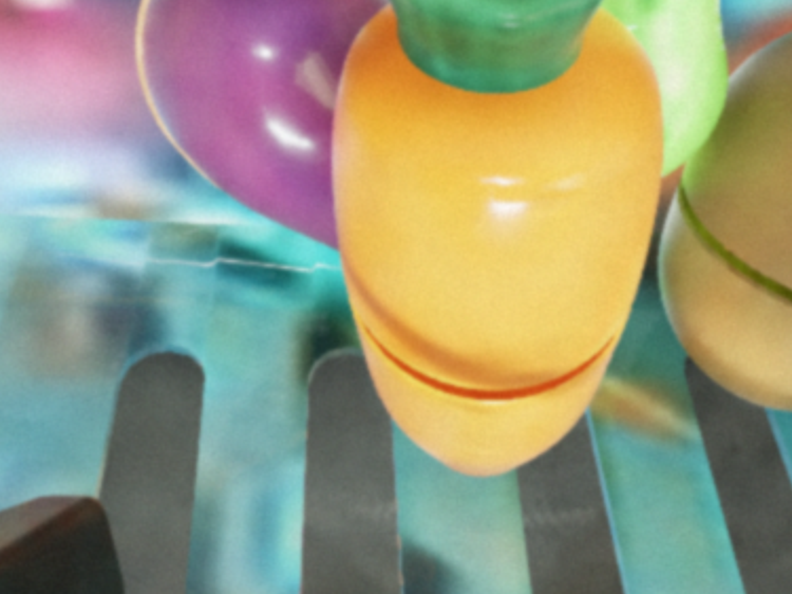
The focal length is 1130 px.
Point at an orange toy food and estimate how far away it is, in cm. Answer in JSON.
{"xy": [505, 34], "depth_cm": 9.5}
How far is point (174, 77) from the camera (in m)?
0.13
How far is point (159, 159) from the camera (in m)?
0.17
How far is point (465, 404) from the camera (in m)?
0.13
